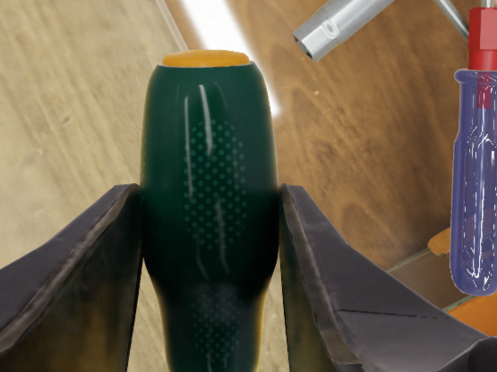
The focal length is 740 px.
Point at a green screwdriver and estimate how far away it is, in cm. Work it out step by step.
Position in the image: (221, 97)
Opposite edges: (139, 210), (279, 210)
Size in the image = 279 - 139 = 140 px
True size ≈ 2.6 cm
Depth = focal length × true size / size in the image = 740 × 2.6 / 140 = 13.7 cm
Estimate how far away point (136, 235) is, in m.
0.14
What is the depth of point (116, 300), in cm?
12.2
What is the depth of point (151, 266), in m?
0.14
